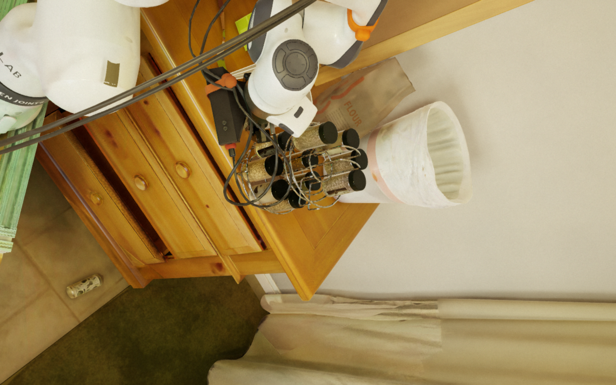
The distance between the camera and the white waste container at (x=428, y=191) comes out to 108.7 cm.
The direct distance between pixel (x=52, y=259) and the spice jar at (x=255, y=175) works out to 94.1 cm.
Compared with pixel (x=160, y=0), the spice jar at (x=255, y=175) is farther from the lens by 54.3 cm.
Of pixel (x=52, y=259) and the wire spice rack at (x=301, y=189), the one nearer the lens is the wire spice rack at (x=301, y=189).
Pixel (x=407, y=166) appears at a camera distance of 108.5 cm.
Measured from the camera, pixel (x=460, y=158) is 123.9 cm away.
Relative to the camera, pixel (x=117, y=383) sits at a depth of 167.3 cm.
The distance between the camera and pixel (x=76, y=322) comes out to 161.8 cm.
